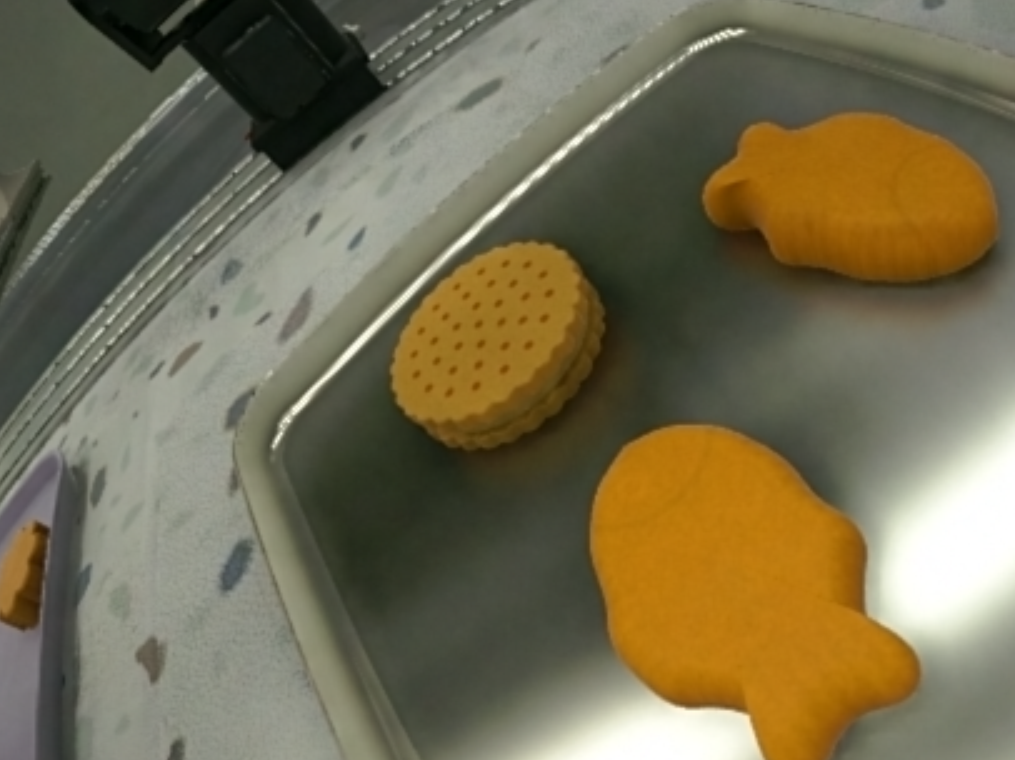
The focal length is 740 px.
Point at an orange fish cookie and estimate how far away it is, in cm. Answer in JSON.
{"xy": [783, 638], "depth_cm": 8.7}
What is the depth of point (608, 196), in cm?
16.7
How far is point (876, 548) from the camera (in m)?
0.100
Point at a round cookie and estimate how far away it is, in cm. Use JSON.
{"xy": [503, 351], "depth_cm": 13.9}
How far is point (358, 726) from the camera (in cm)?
12.2
